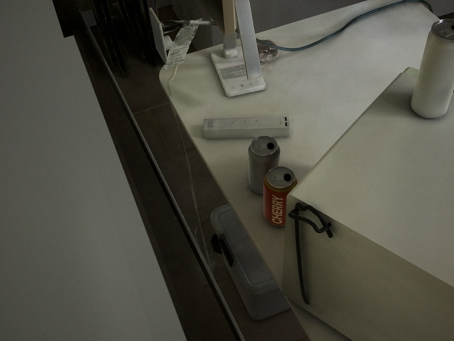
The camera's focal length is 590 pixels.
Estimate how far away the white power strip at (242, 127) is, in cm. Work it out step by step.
Real size: about 19.9 cm
Edge pixels: (203, 128), (290, 126)
Size in pixels = sqrt((290 - 203)^2 + (128 - 126)^2) = 87 px
Distance from the camera = focal length * real size / size in pixels = 590 * 19.9 / 87 = 135.0 cm
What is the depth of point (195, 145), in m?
1.38
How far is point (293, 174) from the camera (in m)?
1.14
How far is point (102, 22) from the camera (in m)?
2.52
